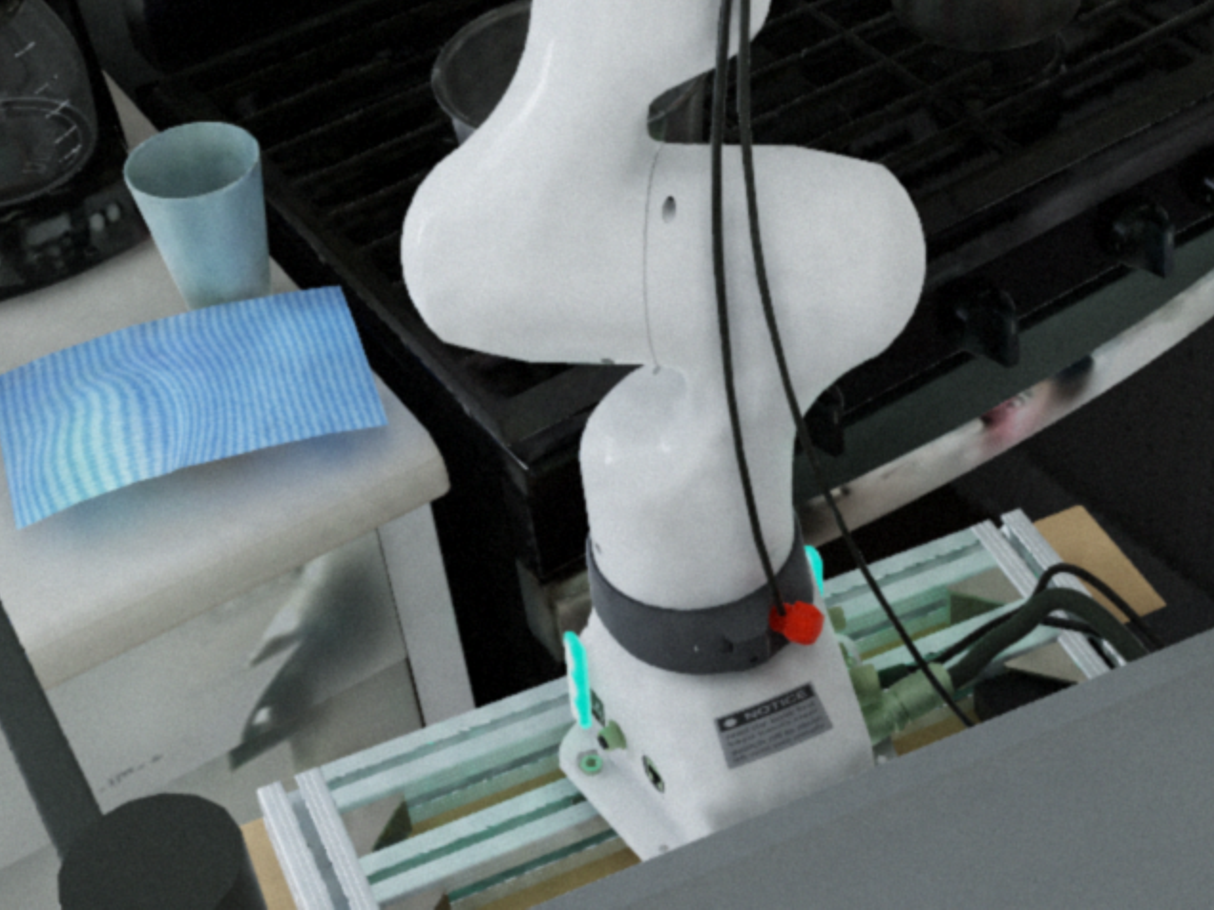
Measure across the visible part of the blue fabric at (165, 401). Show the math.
Actual size ≈ 23.5 cm
Endpoints: (2, 448), (362, 346)
Size in pixels = sqrt((362 - 2)^2 + (448 - 346)^2) = 374 px
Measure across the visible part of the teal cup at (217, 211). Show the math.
Actual size ≈ 7.7 cm
Endpoints: (147, 225), (263, 203)
Size in pixels = sqrt((263 - 147)^2 + (225 - 203)^2) = 118 px
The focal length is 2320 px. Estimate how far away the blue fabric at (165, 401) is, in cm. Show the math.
Depth = focal length * actual size / size in pixels = 2320 * 23.5 / 374 = 145.8 cm
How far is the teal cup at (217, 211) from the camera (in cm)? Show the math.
Depth = focal length * actual size / size in pixels = 2320 * 7.7 / 118 = 151.4 cm
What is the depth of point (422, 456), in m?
1.51
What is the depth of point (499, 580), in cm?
165.1
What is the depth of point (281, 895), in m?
1.33
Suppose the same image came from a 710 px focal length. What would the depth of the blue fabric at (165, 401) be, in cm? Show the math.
Depth = focal length * actual size / size in pixels = 710 * 23.5 / 374 = 44.6 cm
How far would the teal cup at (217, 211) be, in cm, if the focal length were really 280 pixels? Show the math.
Depth = focal length * actual size / size in pixels = 280 * 7.7 / 118 = 18.3 cm
